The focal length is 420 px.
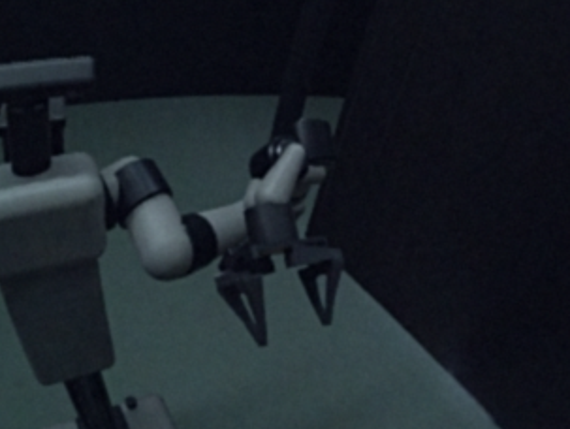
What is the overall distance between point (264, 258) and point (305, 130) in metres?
0.16

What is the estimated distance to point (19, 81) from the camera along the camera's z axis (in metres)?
0.41

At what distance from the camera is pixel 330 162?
529 mm

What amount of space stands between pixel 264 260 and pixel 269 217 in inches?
2.18

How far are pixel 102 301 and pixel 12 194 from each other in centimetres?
25.7

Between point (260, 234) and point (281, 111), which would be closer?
point (260, 234)

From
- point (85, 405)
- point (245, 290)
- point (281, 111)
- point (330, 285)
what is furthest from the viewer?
point (281, 111)

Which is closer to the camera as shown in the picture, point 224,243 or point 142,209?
point 142,209

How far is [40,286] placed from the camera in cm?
55.9

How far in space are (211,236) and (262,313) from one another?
0.24 metres

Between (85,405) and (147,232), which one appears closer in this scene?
(147,232)

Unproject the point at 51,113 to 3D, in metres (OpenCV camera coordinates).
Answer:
(-0.354, -0.151, 0.557)

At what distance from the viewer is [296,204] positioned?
713 mm

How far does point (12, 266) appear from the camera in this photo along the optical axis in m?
0.49

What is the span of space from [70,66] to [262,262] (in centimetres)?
33.4

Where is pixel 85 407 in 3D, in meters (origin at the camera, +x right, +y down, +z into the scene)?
(-0.539, 0.464, 0.927)

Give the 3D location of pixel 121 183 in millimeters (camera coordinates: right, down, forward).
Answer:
(-234, -46, 569)

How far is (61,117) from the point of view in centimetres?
55.4

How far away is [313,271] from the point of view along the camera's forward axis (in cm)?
49.5

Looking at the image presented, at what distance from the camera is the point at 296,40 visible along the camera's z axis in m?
1.69

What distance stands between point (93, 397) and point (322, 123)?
2.884ft

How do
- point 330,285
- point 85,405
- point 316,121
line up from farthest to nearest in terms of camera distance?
point 85,405
point 316,121
point 330,285

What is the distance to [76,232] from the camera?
0.52 metres
